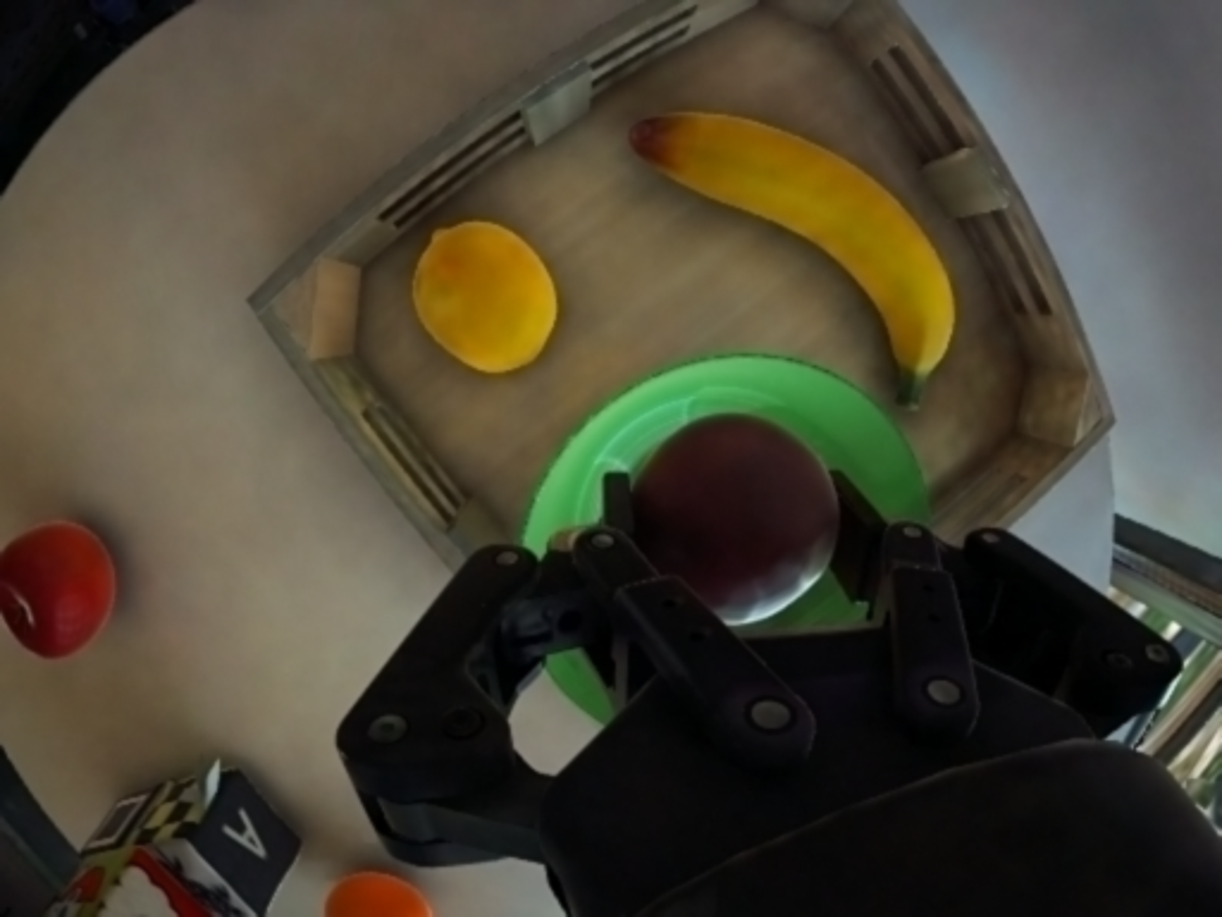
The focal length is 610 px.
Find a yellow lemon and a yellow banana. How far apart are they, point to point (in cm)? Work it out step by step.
Yellow lemon: at (476, 273), depth ≈ 20.6 cm
Yellow banana: at (776, 189), depth ≈ 22.4 cm
Gap across the image ≈ 12.2 cm
Depth gap = 22.4 − 20.6 = 1.8 cm
Straight-line distance = √(gap across the image² + depth gap²) = √(12.2² + 1.8²) = 12.3 cm
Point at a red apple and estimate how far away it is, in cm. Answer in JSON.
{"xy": [77, 583], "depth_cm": 23.4}
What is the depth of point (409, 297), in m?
0.26
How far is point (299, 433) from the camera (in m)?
0.28
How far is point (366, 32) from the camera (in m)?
0.23
